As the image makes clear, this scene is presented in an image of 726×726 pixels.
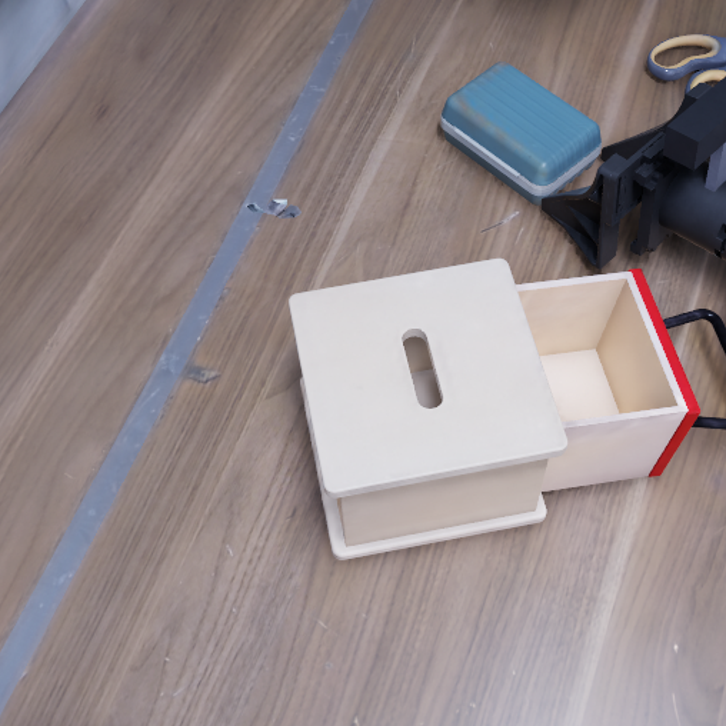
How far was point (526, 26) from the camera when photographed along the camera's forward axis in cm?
102.3

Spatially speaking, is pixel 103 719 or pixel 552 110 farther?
pixel 552 110

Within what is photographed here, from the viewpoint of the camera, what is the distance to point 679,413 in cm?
69.5

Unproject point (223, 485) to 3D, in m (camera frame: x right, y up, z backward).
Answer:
(-0.099, -0.087, -0.776)

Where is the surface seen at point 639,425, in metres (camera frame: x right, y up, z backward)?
(0.176, -0.040, -0.698)

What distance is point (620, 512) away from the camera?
75.6 cm

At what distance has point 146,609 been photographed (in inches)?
28.69

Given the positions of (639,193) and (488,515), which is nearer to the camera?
(488,515)

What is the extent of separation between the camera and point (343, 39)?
1.022 m

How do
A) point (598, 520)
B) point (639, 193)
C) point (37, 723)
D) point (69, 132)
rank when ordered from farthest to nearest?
point (69, 132)
point (639, 193)
point (598, 520)
point (37, 723)

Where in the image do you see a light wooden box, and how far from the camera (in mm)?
(423, 356), 795 mm

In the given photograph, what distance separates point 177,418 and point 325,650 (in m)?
0.209

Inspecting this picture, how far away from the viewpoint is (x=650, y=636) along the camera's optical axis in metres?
0.709

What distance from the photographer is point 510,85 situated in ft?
2.999

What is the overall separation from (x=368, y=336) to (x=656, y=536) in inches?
9.52

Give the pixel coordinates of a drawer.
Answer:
(575, 330)

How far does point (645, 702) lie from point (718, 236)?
1.073 feet

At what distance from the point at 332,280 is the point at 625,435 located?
10.94 inches

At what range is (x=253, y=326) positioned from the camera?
2.786 ft
